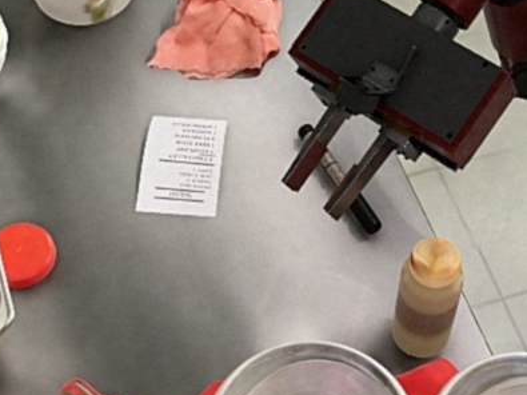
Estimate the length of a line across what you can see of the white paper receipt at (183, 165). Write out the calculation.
True size ≈ 7.8 cm
Endpoints: (142, 161), (220, 170)
Apparent size = √((220 − 142)² + (170 − 161)²) = 79 px
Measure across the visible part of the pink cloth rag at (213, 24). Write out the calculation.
True size ≈ 12.0 cm
Endpoints: (177, 4), (274, 57)
Apparent size = √((274 − 177)² + (57 − 4)²) = 111 px
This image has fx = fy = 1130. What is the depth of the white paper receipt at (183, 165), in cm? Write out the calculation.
Distance = focal length × true size / apparent size = 1130 × 7.8 / 79 = 111.6 cm
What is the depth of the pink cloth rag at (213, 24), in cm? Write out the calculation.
Distance = focal length × true size / apparent size = 1130 × 12.0 / 111 = 122.2 cm
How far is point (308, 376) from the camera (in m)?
0.77
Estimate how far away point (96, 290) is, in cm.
106.5
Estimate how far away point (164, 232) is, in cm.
110.4
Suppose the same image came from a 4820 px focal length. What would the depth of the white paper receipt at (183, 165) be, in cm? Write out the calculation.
Distance = focal length × true size / apparent size = 4820 × 7.8 / 79 = 475.9 cm
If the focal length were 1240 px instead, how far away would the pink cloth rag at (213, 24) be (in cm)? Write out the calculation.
Distance = focal length × true size / apparent size = 1240 × 12.0 / 111 = 134.1 cm
